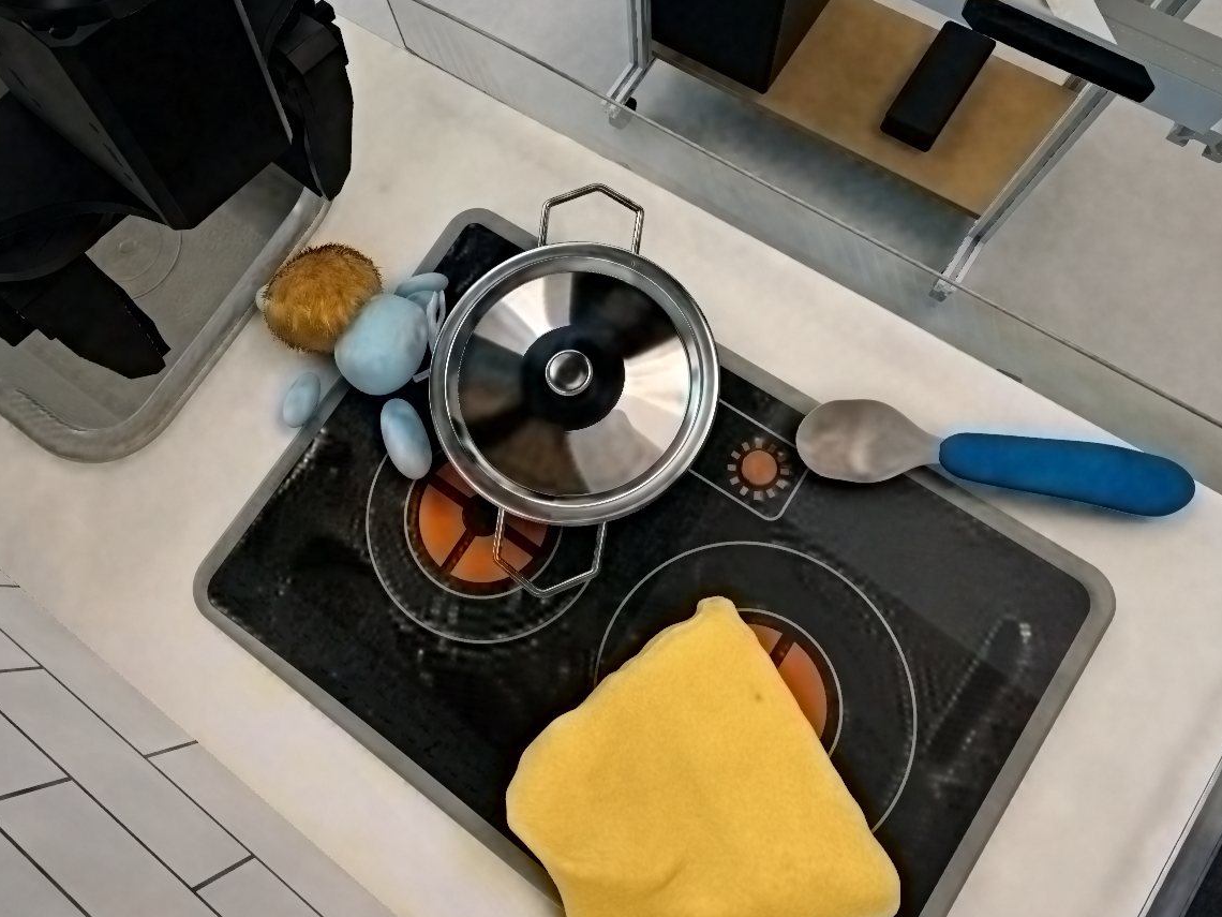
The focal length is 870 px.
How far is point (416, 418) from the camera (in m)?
0.331
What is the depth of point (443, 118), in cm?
37.9
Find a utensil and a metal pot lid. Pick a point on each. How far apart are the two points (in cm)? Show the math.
Utensil: pixel (864, 452), depth ~ 31.3 cm
Metal pot lid: pixel (528, 380), depth ~ 30.7 cm
Difference across the image ~ 12.3 cm
Depth difference = 31.3 - 30.7 = 0.6 cm
Straight-line distance = sqrt(difference across the image**2 + depth difference**2) = sqrt(12.3**2 + 0.6**2) = 12.3 cm
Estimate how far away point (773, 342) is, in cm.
33.5
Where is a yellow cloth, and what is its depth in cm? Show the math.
Position in the image: (665, 832)
Edges: (561, 897), (821, 744)
Size in the image = sqrt((821 - 561)**2 + (897 - 744)**2) = 302 px
True size ~ 9.6 cm
Distance from the camera = focal length * true size / size in the image = 870 * 9.6 / 302 = 27.7 cm
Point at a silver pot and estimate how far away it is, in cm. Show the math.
Position in the image: (697, 324)
Edges: (463, 294), (678, 481)
Size in the image = sqrt((678 - 463)**2 + (481 - 294)**2) = 285 px
True size ~ 10.2 cm
Distance from the camera = focal length * true size / size in the image = 870 * 10.2 / 285 = 31.1 cm
